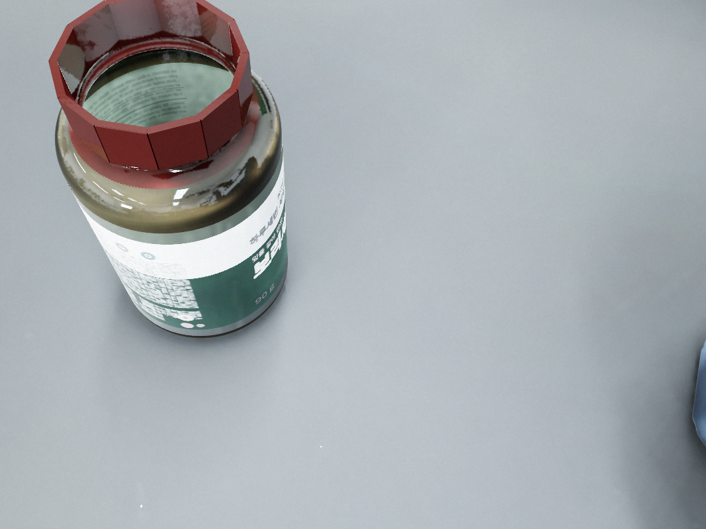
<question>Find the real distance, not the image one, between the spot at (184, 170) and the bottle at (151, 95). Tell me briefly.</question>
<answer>The distance is about 6.0 centimeters.</answer>
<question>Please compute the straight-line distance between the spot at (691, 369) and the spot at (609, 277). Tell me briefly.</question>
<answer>Estimated: 4.7 centimeters.</answer>
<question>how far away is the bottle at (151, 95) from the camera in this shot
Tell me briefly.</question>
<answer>I'd say 21.3 centimeters.</answer>
